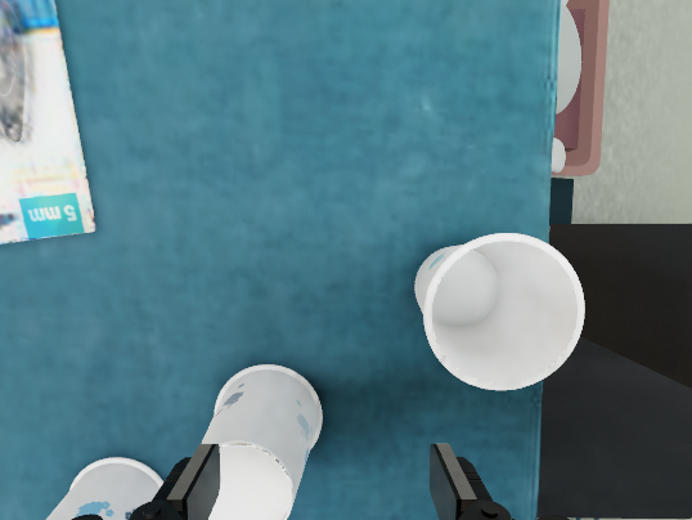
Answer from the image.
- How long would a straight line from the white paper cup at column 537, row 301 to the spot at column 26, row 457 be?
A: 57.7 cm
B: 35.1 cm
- B
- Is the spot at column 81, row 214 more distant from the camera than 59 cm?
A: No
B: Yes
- A
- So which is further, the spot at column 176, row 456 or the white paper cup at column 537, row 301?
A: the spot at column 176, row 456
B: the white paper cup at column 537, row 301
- A
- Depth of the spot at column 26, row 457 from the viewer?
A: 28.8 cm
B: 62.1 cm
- A
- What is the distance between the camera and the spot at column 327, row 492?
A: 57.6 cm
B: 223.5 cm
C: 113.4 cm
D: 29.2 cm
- D
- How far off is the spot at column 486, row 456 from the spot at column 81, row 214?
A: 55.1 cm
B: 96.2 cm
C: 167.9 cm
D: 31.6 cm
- D
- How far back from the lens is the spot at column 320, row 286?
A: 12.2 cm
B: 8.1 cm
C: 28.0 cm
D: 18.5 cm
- C
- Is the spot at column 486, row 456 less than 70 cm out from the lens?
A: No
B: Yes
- B
